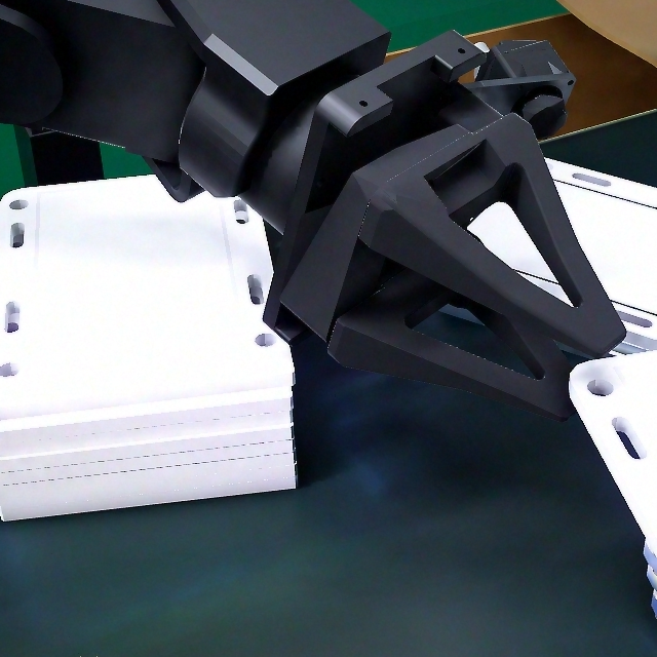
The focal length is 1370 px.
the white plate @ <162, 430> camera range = 47 cm.
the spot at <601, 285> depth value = 41 cm.
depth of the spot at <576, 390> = 41 cm.
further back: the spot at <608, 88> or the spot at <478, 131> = The spot at <608, 88>.
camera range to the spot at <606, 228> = 59 cm.
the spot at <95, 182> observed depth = 57 cm.
